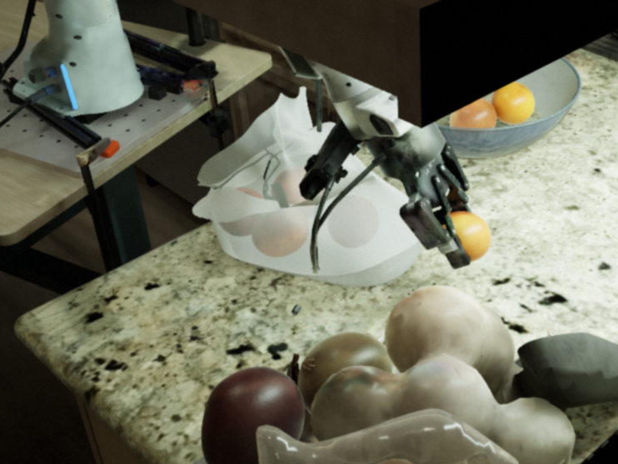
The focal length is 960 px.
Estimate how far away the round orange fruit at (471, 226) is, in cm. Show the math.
True size ~ 5.3 cm
Endpoints: (464, 211), (484, 255)
Apparent size = sqrt((484 - 464)**2 + (255 - 211)**2) = 48 px
Depth = focal length * true size / apparent size = 960 * 5.3 / 48 = 106.0 cm
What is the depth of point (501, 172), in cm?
133.4
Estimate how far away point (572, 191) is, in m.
1.287
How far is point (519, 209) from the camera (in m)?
1.256
